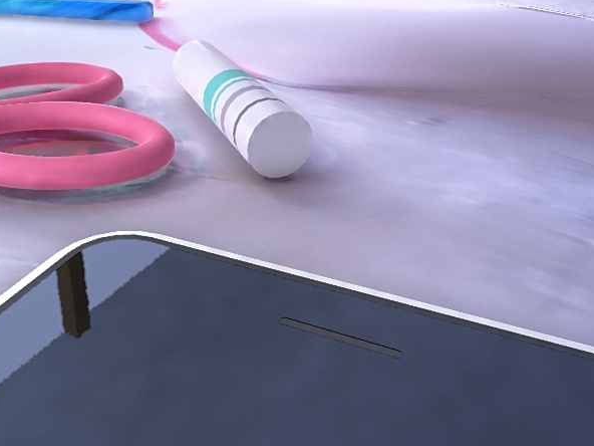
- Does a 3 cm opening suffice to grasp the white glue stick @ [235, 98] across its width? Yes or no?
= yes
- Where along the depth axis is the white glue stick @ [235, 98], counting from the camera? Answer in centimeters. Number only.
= 13.7
